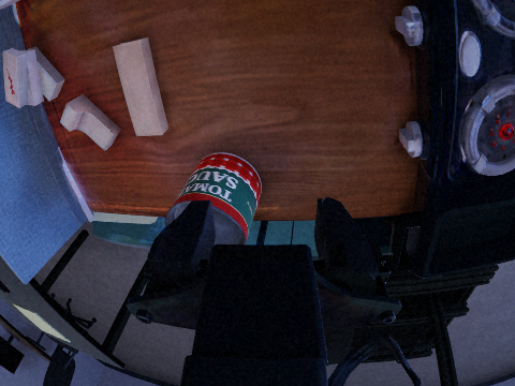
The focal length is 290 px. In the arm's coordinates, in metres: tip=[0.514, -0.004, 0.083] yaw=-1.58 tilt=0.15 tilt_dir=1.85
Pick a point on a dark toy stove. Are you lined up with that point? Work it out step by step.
Dark toy stove: at (490, 112)
Where the gripper would land: (284, 120)
Error right in the picture ≈ 0.161 m
Error up in the picture ≈ 0.040 m
Picture right, in the arm's axes = (cos(yaw), sin(yaw)) = (cos(-1.58), sin(-1.58)) = (-0.009, -1.000)
Picture up, in the arm's axes = (-sin(yaw), cos(yaw)) = (1.000, -0.009)
Move = error right · picture right + error up · picture up = 0.161 · (-0.009, -1.000) + 0.040 · (1.000, -0.009) = (0.039, -0.161) m
Target = tip + move = (0.514, -0.004) + (0.039, -0.161) = (0.553, -0.165) m
Length of the move = √(0.039² + (-0.161)²) = 0.166 m
Lined up (within 0.02 m)? 0.166 ≥ 0.02, so no
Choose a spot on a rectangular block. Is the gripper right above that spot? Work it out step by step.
Rectangular block: at (18, 64)
Where the gripper would land: (284, 120)
Error right in the picture ≈ -0.265 m
Error up in the picture ≈ 0.075 m
Picture right, in the arm's axes = (cos(yaw), sin(yaw)) = (cos(-1.58), sin(-1.58)) = (-0.009, -1.000)
Picture up, in the arm's axes = (-sin(yaw), cos(yaw)) = (1.000, -0.009)
Move = error right · picture right + error up · picture up = -0.265 · (-0.009, -1.000) + 0.075 · (1.000, -0.009) = (0.077, 0.264) m
Target = tip + move = (0.514, -0.004) + (0.077, 0.264) = (0.591, 0.260) m
Length of the move = √(0.077² + 0.264²) = 0.275 m
Lined up (within 0.02 m)? 0.275 ≥ 0.02, so no
